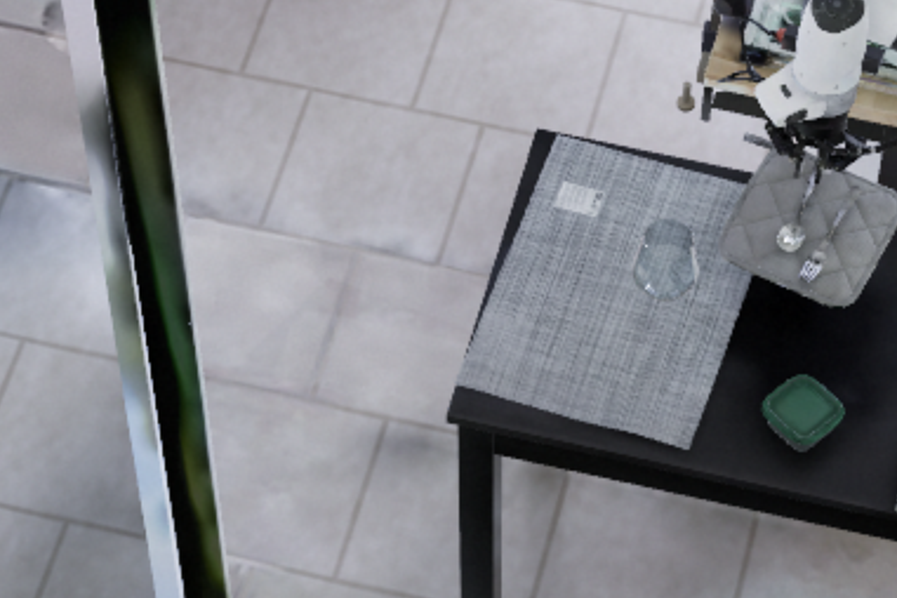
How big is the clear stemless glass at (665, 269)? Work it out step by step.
Real size: about 11.2 cm
Edges: (665, 218), (665, 301)
Size in the image = 301 - 218 = 83 px
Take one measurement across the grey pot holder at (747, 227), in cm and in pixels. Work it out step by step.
Real size: about 20.9 cm
Edges: (739, 195), (880, 255)
Size in the image = sqrt((880 - 739)^2 + (255 - 195)^2) = 153 px
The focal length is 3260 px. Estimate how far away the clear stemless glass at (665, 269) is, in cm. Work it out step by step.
Depth = focal length * real size / size in the image = 3260 * 11.2 / 83 = 439.9 cm
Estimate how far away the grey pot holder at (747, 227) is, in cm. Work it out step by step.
Depth = focal length * real size / size in the image = 3260 * 20.9 / 153 = 445.3 cm
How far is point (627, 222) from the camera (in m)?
4.543
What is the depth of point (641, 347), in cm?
442.2
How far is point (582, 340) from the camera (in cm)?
442.7
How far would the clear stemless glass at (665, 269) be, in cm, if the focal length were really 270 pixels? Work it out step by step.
Depth = focal length * real size / size in the image = 270 * 11.2 / 83 = 36.4 cm
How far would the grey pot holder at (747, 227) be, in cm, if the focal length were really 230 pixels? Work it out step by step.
Depth = focal length * real size / size in the image = 230 * 20.9 / 153 = 31.4 cm
